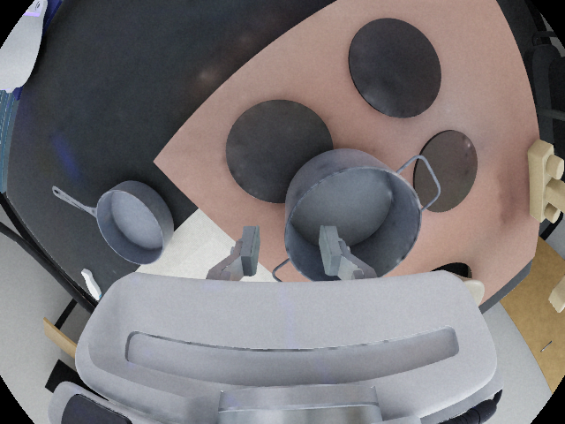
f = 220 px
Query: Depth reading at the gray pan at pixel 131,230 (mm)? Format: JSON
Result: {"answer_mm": 292}
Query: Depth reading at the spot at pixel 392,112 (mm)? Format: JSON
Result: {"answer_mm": 177}
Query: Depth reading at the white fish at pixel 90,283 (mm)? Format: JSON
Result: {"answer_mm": 353}
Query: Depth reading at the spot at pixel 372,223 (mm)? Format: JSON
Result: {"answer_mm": 230}
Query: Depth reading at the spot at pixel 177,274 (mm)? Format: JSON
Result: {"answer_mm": 334}
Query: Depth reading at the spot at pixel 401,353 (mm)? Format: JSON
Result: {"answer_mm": 69}
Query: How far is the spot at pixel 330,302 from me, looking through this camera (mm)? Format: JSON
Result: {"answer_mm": 93}
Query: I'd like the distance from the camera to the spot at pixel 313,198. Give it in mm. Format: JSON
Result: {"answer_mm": 216}
